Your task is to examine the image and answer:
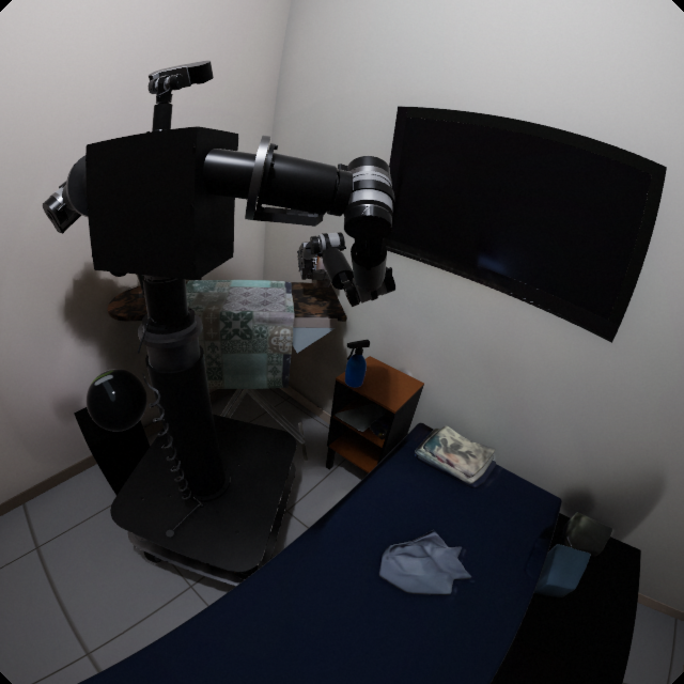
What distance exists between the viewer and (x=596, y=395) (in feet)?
2.921

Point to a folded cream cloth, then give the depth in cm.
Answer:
(459, 452), 115.0 cm

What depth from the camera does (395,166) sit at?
3.710ft

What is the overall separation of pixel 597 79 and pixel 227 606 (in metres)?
1.864

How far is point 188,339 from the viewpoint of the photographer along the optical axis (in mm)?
688

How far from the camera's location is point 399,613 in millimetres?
673

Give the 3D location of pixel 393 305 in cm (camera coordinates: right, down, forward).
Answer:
(21.8, -15.5, 136.2)

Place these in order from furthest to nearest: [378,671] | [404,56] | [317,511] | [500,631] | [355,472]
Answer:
[355,472] → [317,511] → [404,56] → [500,631] → [378,671]

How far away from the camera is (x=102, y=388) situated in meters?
1.052

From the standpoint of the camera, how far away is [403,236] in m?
1.223

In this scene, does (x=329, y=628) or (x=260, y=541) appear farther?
(x=260, y=541)

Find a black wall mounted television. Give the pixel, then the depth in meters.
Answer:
(498, 187), 0.918 meters

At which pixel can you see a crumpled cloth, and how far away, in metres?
(434, 564), 0.775 metres

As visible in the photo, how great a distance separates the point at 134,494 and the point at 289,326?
0.845m

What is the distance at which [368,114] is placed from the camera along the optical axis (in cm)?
111.6

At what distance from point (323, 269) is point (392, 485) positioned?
0.861 meters

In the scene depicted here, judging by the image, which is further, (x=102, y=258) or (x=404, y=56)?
(x=404, y=56)

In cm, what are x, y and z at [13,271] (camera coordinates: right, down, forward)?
(-123.3, -26.3, 76.3)

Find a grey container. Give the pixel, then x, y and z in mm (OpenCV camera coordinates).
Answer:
(585, 528), at (969, 743, 900)

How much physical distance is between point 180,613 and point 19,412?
108.7cm

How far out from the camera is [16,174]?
63.1 cm
